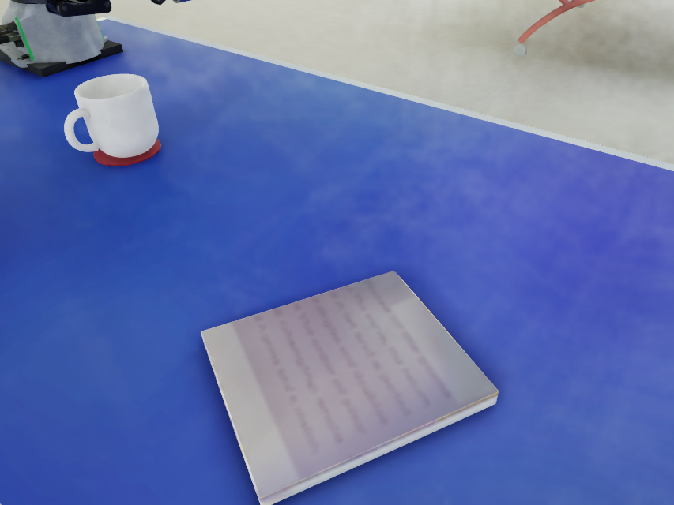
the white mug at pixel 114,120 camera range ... 71 cm.
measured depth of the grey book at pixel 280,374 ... 44 cm.
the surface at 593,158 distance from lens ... 73 cm.
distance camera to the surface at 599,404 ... 42 cm.
